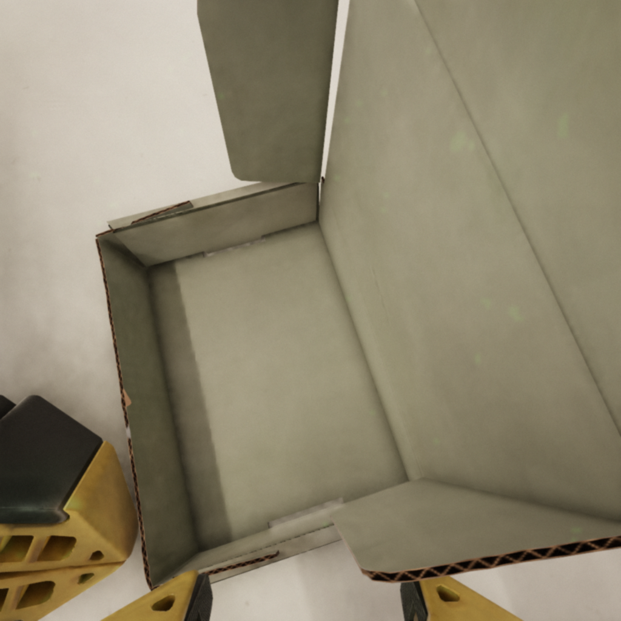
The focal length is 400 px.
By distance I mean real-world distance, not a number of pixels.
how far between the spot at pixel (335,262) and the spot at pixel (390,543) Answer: About 15.0 centimeters
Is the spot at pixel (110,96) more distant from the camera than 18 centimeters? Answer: Yes
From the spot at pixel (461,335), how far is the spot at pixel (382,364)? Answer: About 7.3 centimeters
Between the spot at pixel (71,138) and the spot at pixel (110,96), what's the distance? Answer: About 3.8 centimeters
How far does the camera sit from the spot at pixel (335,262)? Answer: About 20.6 centimeters
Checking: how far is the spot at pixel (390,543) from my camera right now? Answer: About 7.3 centimeters
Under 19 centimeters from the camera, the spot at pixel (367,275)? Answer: Yes
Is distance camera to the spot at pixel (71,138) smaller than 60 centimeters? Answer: Yes
